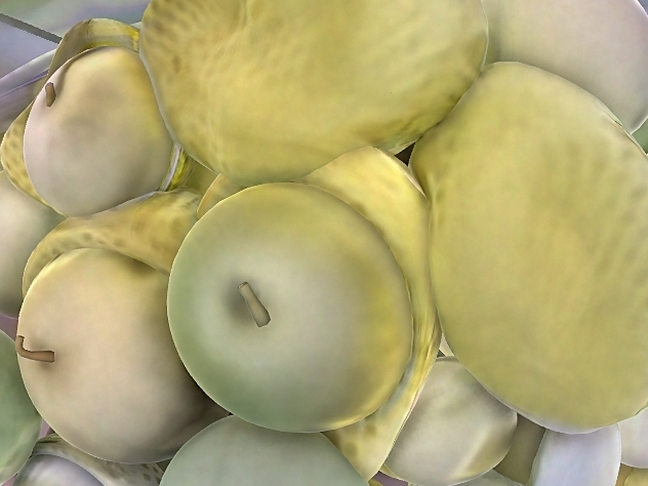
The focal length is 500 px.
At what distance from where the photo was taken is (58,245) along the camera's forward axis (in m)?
0.215

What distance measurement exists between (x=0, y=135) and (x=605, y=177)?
292 mm

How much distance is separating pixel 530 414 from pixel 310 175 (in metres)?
0.124

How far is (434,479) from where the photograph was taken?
7.96 inches

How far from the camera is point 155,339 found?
0.195 m

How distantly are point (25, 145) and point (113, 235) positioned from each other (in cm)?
5.9

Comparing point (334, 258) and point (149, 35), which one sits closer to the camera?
point (334, 258)

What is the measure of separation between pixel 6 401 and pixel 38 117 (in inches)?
5.23

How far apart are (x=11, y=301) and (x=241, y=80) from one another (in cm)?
19.2

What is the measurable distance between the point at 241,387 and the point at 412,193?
86 millimetres

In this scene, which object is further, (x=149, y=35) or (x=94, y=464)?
(x=94, y=464)

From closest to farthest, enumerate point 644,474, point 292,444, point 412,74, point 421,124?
point 412,74, point 421,124, point 292,444, point 644,474

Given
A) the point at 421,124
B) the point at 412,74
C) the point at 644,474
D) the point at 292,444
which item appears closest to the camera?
the point at 412,74

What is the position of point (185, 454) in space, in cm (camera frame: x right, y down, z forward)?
(-5.9, 8.9, 19.5)

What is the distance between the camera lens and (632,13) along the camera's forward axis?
0.488ft

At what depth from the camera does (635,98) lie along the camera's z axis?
0.156 m

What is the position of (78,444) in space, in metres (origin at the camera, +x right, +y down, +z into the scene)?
(-0.112, 0.089, 0.196)

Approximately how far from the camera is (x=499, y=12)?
16.3 cm

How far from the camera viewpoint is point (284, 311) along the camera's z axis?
0.494 feet

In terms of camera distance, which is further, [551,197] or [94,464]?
[94,464]

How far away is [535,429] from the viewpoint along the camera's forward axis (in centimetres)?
19.7

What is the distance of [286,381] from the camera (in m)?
0.153

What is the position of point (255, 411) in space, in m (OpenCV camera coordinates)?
(-0.023, 0.057, 0.163)
